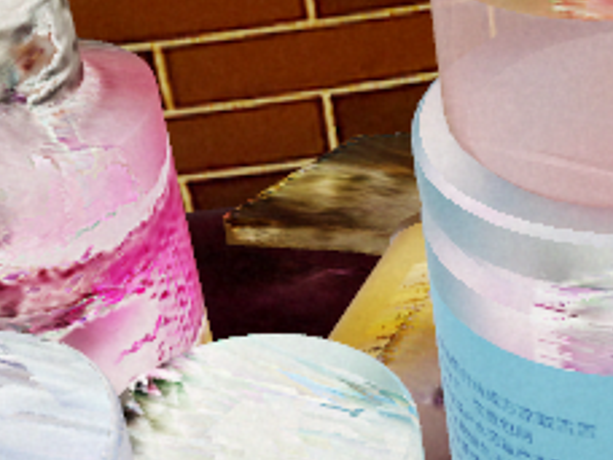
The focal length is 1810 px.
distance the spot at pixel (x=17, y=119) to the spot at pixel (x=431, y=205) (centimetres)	13.1
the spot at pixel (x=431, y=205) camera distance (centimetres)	41.1
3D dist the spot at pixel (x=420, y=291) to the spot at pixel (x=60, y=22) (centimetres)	14.1
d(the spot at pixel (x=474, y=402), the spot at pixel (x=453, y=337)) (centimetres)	1.7
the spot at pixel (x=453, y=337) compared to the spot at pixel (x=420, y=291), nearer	spot at pixel (x=453, y=337)
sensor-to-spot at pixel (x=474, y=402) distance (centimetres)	43.2
